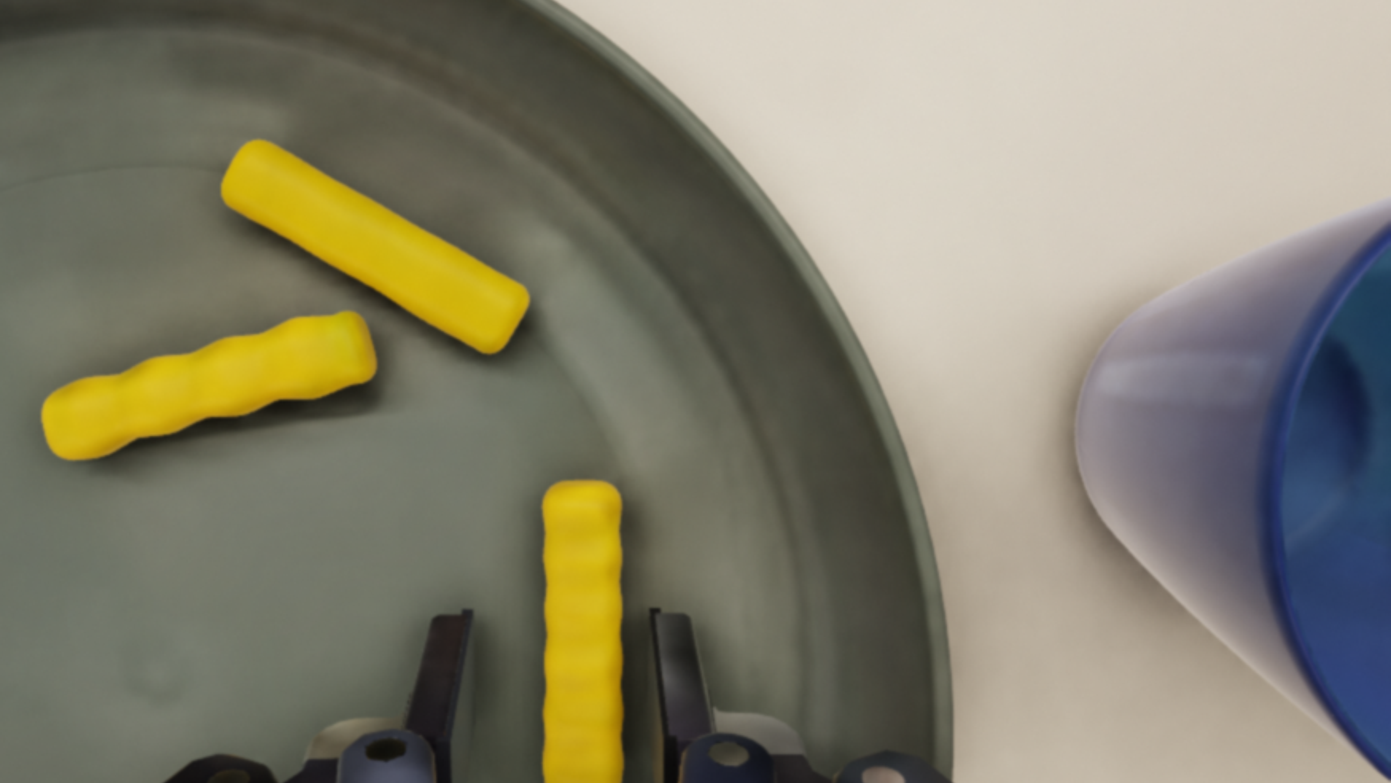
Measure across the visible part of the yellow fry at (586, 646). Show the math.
Actual span ≈ 1.2 cm
Endpoints: (546, 646), (622, 646)
Span in pixels = 622 - 546 = 76 px
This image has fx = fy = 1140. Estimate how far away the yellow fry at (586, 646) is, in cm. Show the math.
Distance = focal length * actual span / span in pixels = 1140 * 1.2 / 76 = 18.0 cm
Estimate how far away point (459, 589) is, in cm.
19.3
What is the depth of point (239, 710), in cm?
19.3
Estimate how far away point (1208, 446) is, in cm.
13.4
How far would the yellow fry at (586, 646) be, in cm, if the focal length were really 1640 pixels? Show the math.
Distance = focal length * actual span / span in pixels = 1640 * 1.2 / 76 = 25.9 cm
